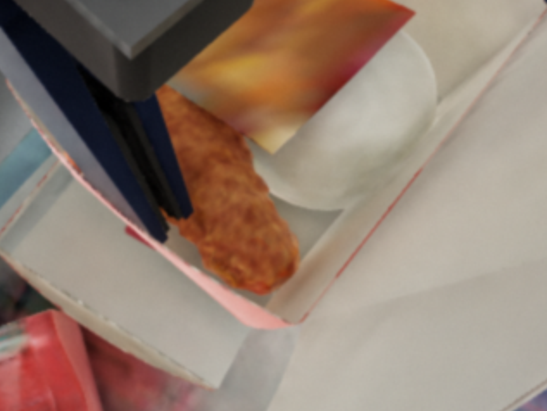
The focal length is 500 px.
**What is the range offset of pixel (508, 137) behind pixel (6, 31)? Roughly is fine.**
5 cm.

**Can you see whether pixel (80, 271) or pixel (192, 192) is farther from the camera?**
Pixel (80, 271).

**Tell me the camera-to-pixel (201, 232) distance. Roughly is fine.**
18 cm.

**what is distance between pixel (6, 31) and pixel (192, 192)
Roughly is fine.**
11 cm.

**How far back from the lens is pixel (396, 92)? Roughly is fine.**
20 cm.

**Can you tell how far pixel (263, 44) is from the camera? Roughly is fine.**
19 cm.

